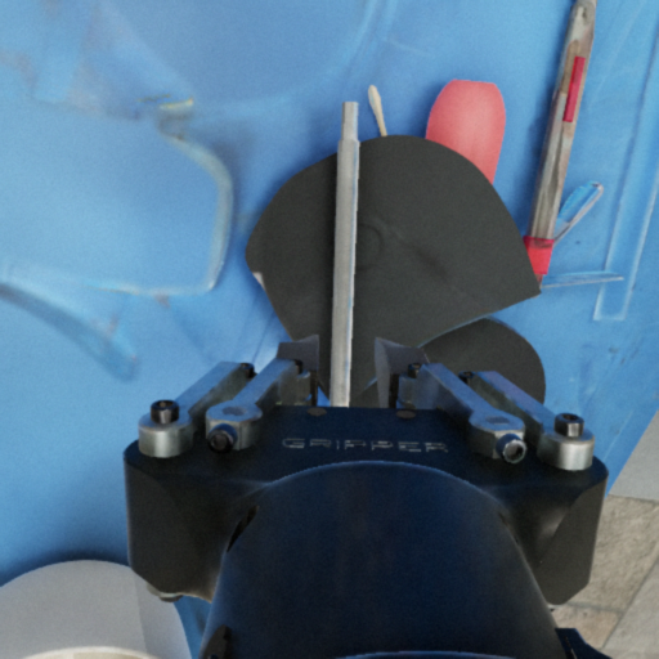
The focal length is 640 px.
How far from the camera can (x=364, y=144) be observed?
0.244 m

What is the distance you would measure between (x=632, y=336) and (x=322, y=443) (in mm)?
276

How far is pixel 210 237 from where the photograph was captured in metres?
0.256

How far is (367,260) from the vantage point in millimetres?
256

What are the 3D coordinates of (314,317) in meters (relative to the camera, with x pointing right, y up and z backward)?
(-0.006, 0.005, -0.263)

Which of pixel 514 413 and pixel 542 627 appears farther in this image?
pixel 514 413

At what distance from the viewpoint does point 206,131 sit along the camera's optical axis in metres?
0.241

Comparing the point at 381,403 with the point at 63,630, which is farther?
the point at 63,630

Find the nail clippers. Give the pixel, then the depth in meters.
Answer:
[577,207], 0.293 meters

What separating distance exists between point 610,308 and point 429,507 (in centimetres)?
28.7

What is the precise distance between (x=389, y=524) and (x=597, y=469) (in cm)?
6.1

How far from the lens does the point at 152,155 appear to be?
238mm

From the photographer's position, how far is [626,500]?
111.8 centimetres

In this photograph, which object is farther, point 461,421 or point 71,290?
point 71,290

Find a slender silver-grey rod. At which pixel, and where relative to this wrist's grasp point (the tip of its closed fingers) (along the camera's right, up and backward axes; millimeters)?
(345,279), offset (0, 24, -13)

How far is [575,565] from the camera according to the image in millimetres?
118

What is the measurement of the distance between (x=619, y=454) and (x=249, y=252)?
26.0cm

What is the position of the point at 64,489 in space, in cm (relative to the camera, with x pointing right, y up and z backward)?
(-11.5, -6.9, -27.5)

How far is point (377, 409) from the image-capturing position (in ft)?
0.475
